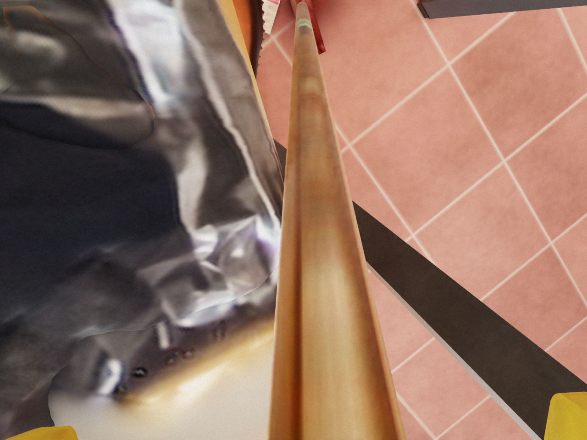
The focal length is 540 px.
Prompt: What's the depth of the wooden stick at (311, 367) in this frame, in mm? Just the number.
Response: 92

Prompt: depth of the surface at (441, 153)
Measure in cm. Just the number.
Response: 139.3

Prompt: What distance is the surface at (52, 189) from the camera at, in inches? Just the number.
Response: 7.1

